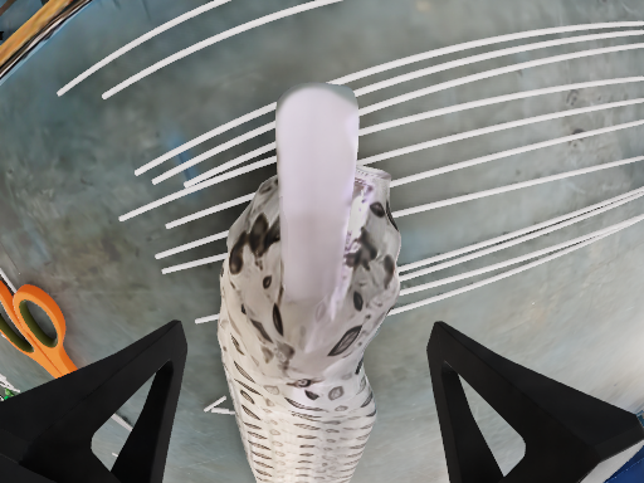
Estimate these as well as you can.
point [531, 220] distance from lens: 6.0 inches
the orange scissors seen at [15, 307] distance from viewpoint: 5.9 inches
point [411, 198] distance from lens: 5.6 inches
est. distance point [411, 198] to the long white tube seen at [367, 128]: 1.5 inches
